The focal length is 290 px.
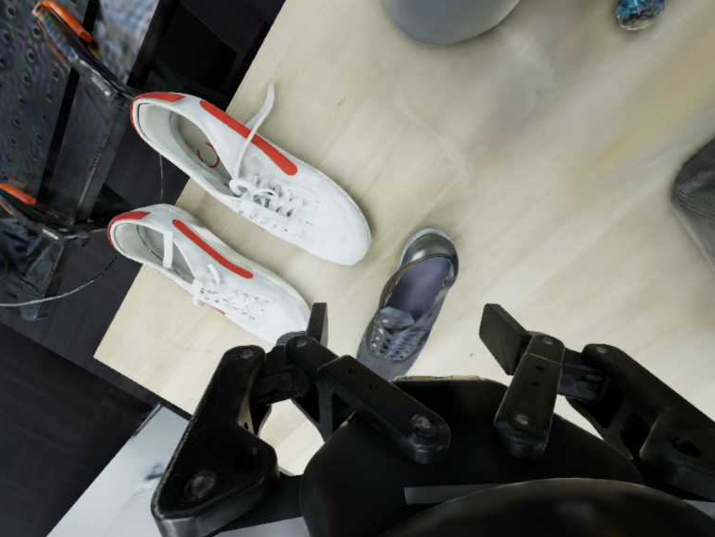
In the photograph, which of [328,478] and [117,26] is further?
[117,26]

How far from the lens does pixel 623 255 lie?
332mm

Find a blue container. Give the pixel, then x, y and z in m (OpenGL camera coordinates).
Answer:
[451,21], at (0.075, 0.189, -0.246)

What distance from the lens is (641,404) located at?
8.2 cm

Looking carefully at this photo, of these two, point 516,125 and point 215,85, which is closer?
point 516,125

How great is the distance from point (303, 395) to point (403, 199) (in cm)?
27.3

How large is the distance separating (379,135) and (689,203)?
0.321 m

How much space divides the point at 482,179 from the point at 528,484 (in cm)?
33.7

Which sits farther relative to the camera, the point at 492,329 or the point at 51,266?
the point at 51,266

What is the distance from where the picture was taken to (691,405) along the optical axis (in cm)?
7.7

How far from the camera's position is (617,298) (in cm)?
34.7

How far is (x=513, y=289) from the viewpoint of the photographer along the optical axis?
0.358 metres

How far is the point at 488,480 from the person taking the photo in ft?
0.193

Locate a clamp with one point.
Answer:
(80,62)

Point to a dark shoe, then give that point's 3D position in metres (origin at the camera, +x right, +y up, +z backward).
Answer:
(395, 348), at (0.047, -0.096, -0.330)

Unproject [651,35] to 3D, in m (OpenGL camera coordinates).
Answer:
(0.269, 0.209, -0.276)

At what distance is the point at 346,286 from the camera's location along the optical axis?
38.0cm

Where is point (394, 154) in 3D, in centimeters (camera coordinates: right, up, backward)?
(4.3, 12.0, -32.9)

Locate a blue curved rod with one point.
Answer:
[638,14]

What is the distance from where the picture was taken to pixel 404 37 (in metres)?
0.299

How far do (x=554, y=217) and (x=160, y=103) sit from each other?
1.323ft
